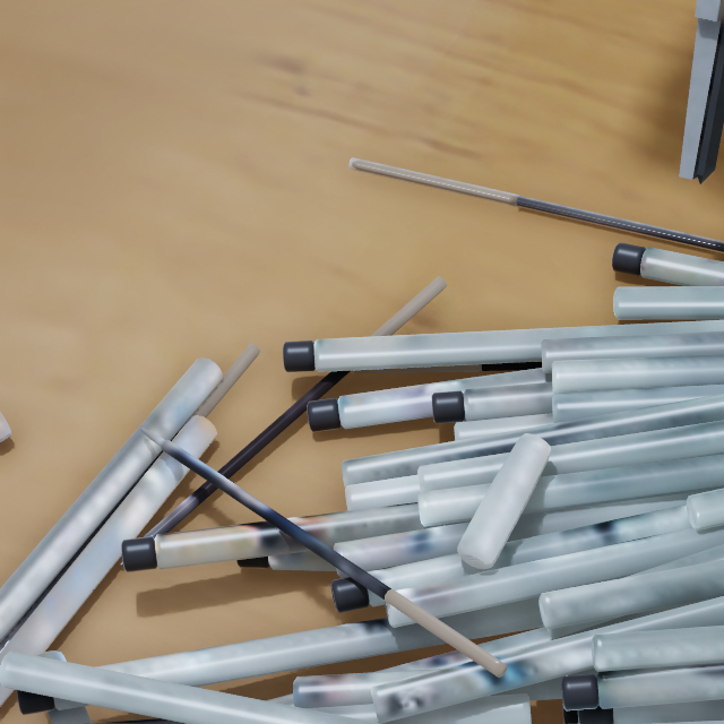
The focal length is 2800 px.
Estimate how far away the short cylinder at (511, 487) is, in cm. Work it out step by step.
Physical span: about 3.9 cm
Edges: (470, 565), (539, 437)
Span in the image = sqrt((539 - 470)^2 + (565 - 437)^2) = 145 px
Depth = focal length * physical span / span in the image = 2800 * 3.9 / 145 = 75.3 cm
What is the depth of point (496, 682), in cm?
70.2
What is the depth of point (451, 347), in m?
0.79
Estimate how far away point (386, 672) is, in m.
0.72
